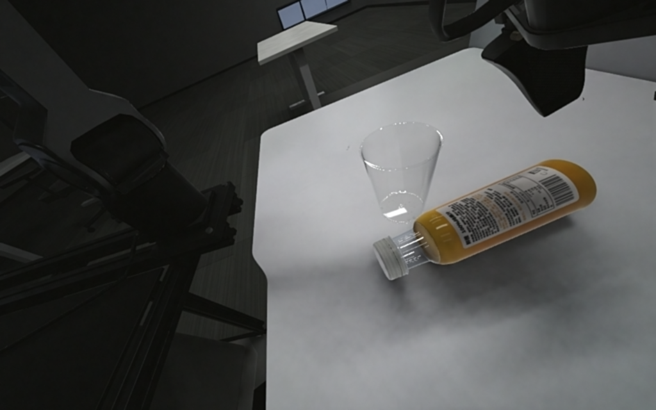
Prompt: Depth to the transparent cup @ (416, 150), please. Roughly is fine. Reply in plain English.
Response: I'd say 22 cm.

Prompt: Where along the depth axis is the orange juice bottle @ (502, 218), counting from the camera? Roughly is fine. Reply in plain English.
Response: Roughly 17 cm from the viewpoint.

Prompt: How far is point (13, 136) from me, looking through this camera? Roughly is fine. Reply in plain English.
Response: Approximately 18 cm.

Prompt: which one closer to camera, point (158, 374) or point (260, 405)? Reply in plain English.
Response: Point (158, 374) is nearer.

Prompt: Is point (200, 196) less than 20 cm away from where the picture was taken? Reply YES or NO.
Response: NO.

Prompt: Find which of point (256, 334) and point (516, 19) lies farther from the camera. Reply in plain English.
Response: Point (256, 334) is further away.

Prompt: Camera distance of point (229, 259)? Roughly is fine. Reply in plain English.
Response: That's 129 cm.

